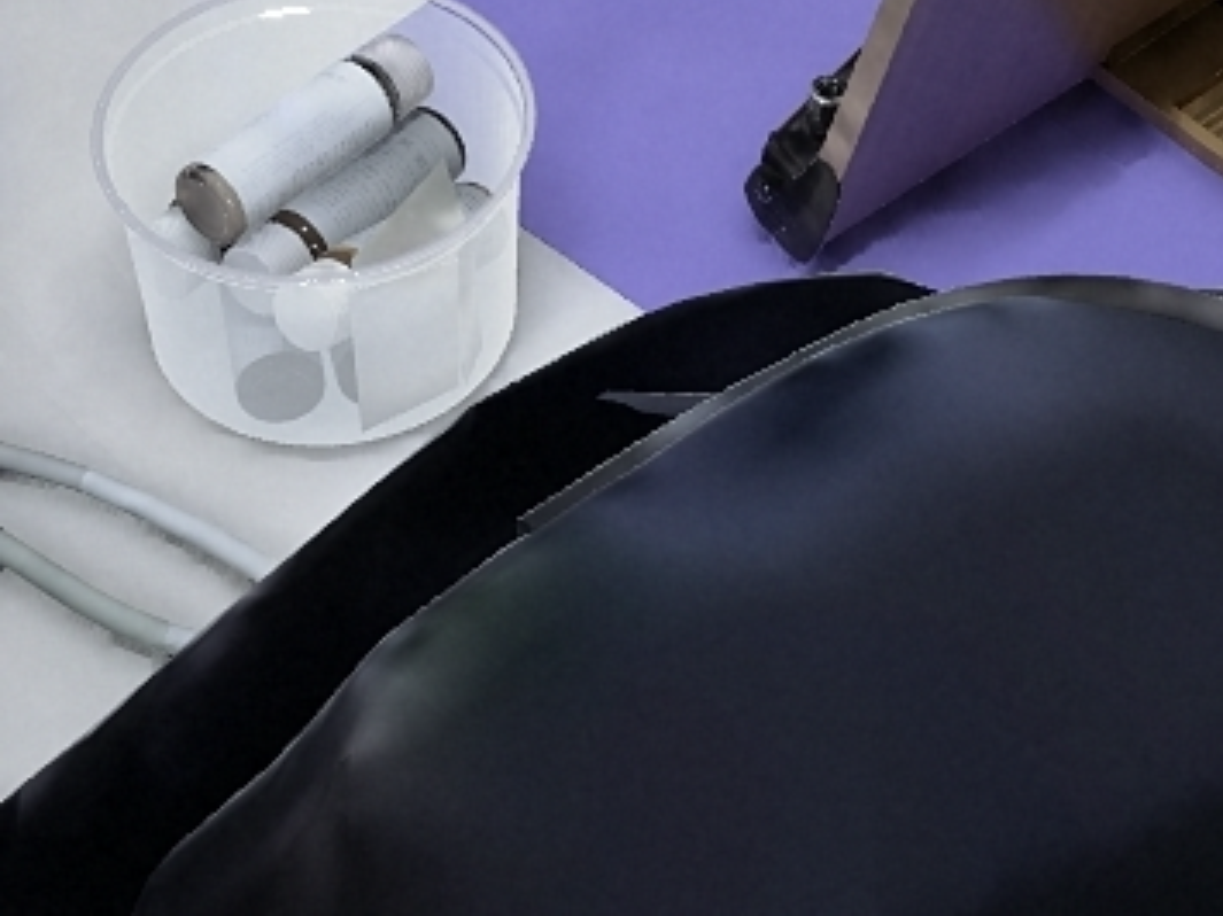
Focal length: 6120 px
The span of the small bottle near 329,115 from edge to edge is 0.02m.
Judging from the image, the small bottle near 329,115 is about 0.07m long.
